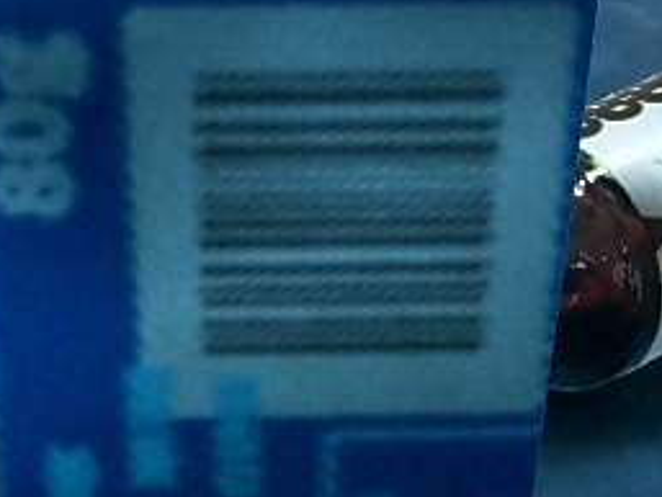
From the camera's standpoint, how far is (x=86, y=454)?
14.9 cm

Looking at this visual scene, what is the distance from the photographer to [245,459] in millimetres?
150

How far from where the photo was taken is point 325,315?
5.66 inches

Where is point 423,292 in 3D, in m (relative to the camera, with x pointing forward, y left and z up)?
(0.143, -0.007, -0.003)

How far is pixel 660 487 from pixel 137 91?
13.08 inches

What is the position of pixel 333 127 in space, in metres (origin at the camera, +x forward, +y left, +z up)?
(0.136, 0.000, 0.009)

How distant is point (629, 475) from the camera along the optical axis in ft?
1.47

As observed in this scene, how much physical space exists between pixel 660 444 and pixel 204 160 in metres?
0.34

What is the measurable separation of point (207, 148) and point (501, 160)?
22 millimetres

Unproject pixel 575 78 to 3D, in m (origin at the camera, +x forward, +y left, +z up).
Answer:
(0.135, -0.018, 0.012)

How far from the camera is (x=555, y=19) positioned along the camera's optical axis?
13.2cm

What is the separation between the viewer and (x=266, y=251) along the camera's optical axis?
0.461 ft

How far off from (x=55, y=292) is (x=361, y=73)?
29 millimetres

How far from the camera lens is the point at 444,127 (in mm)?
136

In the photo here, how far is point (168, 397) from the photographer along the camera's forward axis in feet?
0.48

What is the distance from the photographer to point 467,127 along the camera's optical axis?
5.36 inches
